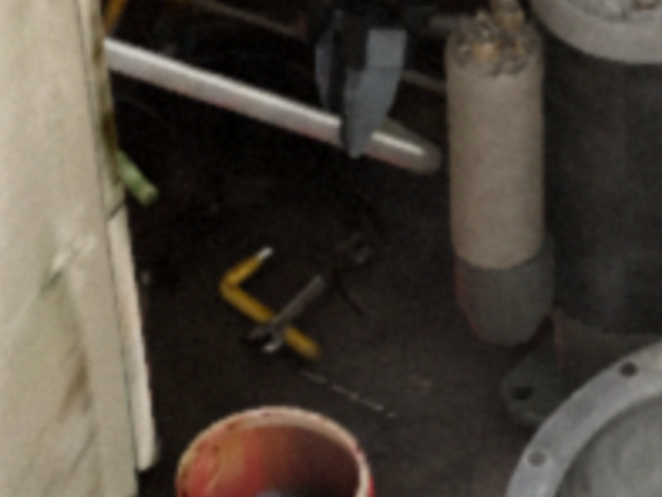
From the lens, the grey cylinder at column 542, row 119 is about three hundred twenty-one centimetres away.
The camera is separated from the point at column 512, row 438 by three hundred forty centimetres.
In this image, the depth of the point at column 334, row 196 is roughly three hundred fifty-five centimetres.
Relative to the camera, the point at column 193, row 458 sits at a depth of three hundred fifteen centimetres.
